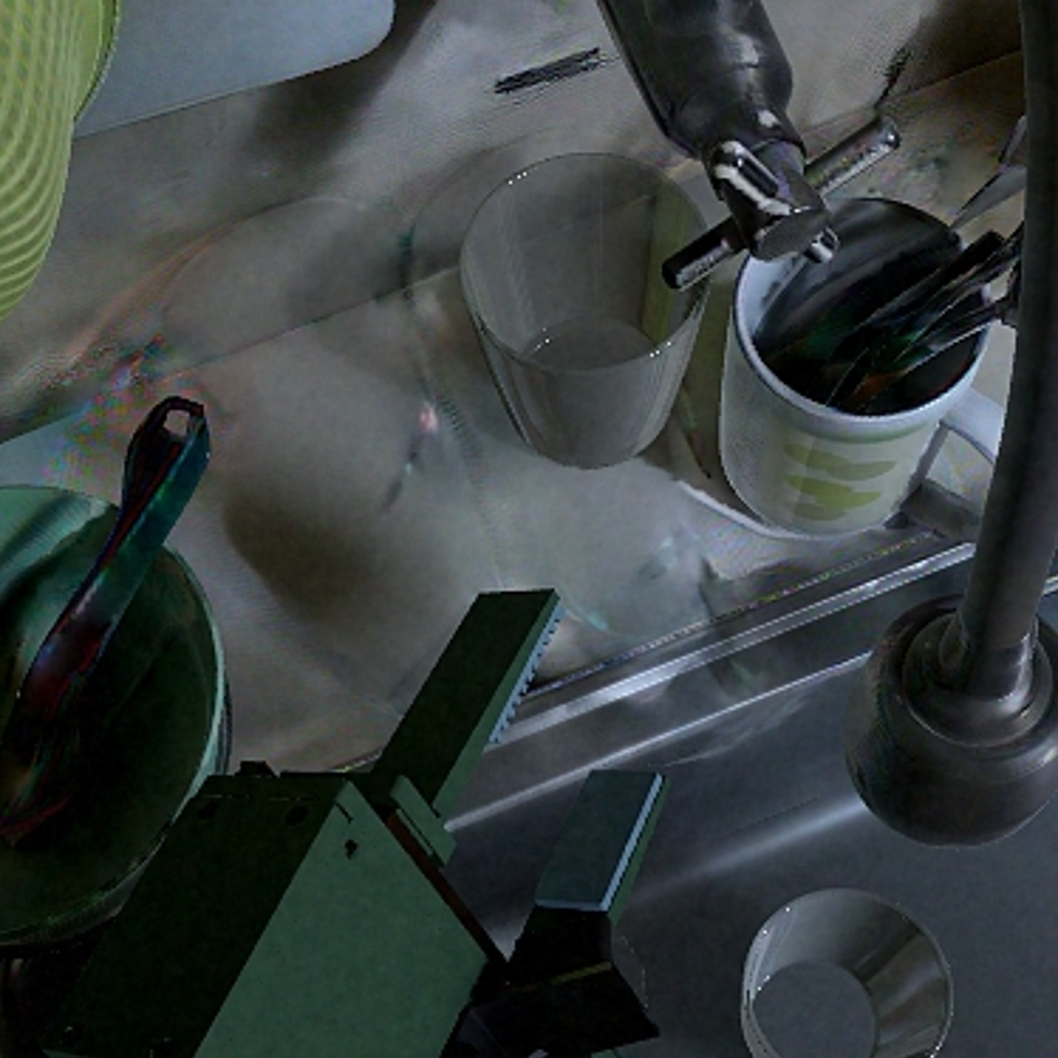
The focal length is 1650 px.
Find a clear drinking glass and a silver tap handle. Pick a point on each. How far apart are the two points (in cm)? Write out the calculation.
Clear drinking glass: at (835, 1019), depth ≈ 65.7 cm
Silver tap handle: at (770, 202), depth ≈ 38.2 cm
Offset across the image ≈ 25.8 cm
Depth offset = 65.7 - 38.2 = 27.5 cm
Straight-line distance = sqrt(offset across the image^2 + depth offset^2) = sqrt(25.8^2 + 27.5^2) = 37.7 cm
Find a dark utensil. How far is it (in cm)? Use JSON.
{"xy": [43, 751], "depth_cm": 55.2}
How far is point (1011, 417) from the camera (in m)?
0.286
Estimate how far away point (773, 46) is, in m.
0.392
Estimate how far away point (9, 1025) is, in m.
0.573
